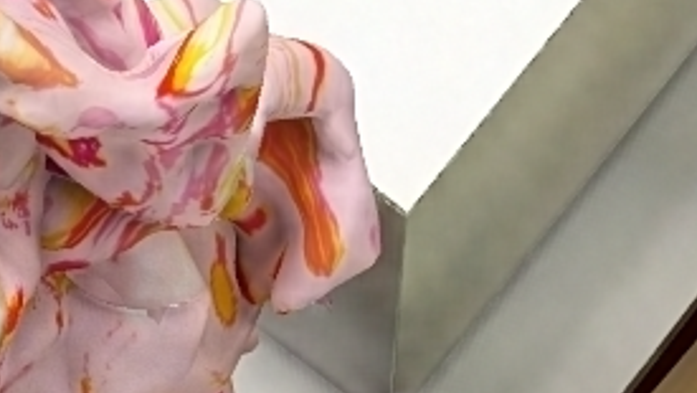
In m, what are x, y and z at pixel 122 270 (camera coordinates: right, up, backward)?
(-0.118, -0.038, -2.873)

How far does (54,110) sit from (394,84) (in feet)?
1.782

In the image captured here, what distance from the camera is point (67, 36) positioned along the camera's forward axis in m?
2.748

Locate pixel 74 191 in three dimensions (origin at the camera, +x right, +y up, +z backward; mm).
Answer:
(-140, 3, -2818)

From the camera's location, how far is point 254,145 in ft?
9.218

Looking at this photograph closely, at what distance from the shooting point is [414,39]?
3.212 metres

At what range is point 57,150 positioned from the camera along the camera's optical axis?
2782 millimetres

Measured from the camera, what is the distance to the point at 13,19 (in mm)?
2716

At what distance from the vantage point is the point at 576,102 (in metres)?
3.415

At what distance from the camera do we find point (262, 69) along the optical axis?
272.9cm

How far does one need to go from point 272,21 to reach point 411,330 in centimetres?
28.3

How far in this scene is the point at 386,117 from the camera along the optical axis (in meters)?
3.198

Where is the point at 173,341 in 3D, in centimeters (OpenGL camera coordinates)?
(-9.2, -7.6, -288.6)

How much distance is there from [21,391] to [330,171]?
20.7 centimetres

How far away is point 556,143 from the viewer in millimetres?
3440
